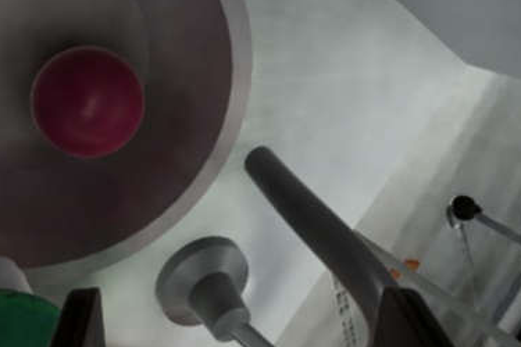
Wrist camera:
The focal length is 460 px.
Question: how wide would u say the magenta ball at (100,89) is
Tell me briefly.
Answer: About 0.047 m, judging by the image.

